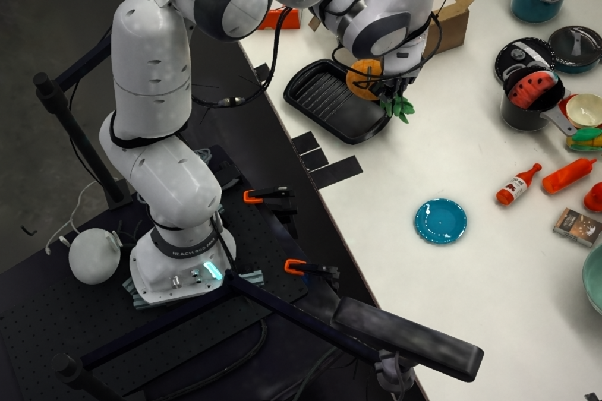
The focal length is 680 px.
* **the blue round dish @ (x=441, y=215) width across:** 0.1 meters
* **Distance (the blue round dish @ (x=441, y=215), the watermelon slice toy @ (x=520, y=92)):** 0.3 meters
